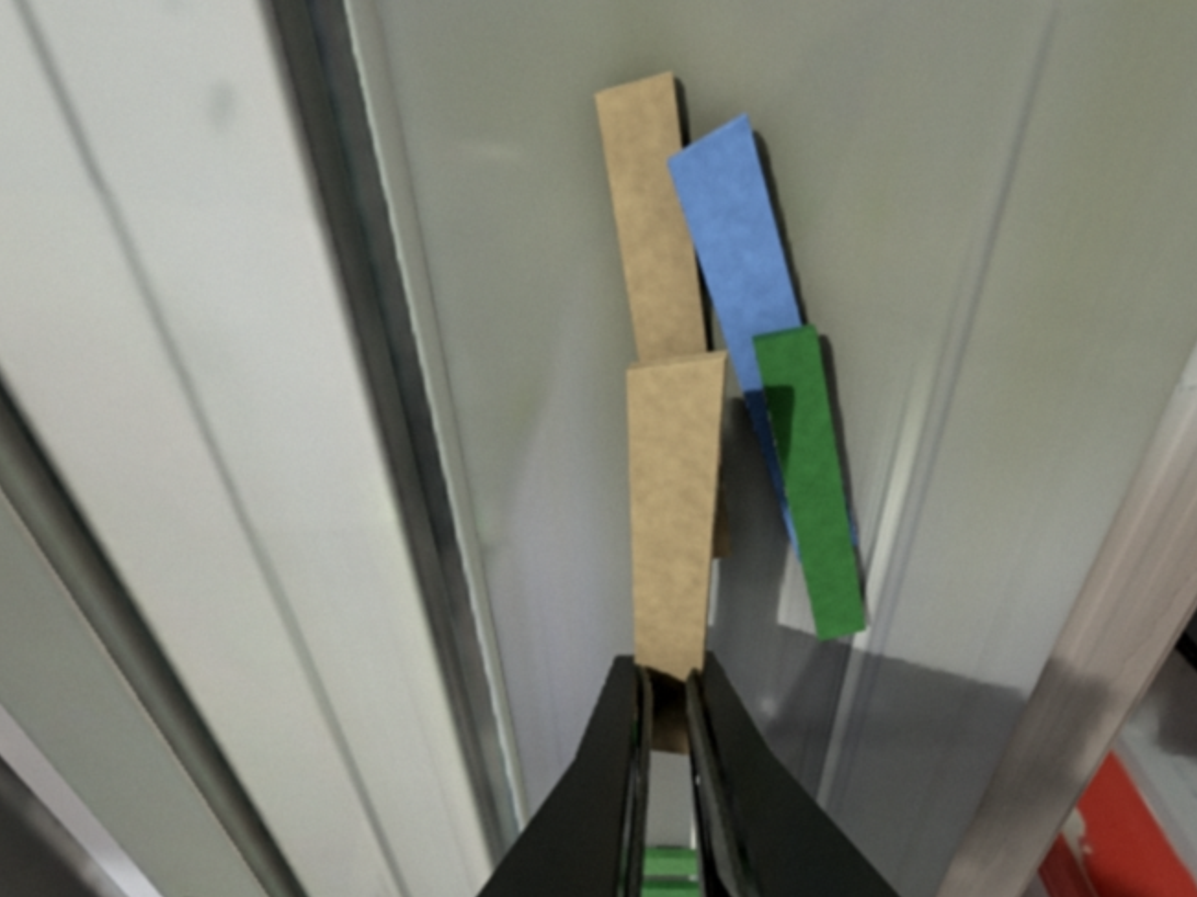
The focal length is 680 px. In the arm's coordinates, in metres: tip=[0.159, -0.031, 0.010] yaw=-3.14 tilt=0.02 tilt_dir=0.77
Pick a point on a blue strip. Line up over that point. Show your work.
Blue strip: at (699, 171)
Going straight down, the gripper lands at: (667, 585)
Offset right in the image ≈ 0.003 m
Offset up in the image ≈ 0.088 m
Image right, in the arm's axes = (cos(yaw), sin(yaw)) = (cos(-3.14), sin(-3.14)) = (-1.000, -0.002)
Image up, in the arm's axes = (-sin(yaw), cos(yaw)) = (0.002, -1.000)
Move = offset right · image right + offset up · image up = 0.003 · (-1.000, -0.002) + 0.088 · (0.002, -1.000) = (-0.003, -0.088) m
Target = tip + move = (0.159, -0.031) + (-0.003, -0.088) = (0.156, -0.119) m
Distance to move = √((-0.003)² + (-0.088)²) = 0.088 m
Lined up to begin with (within 0.02 m)? 0.088 ≥ 0.02, so no
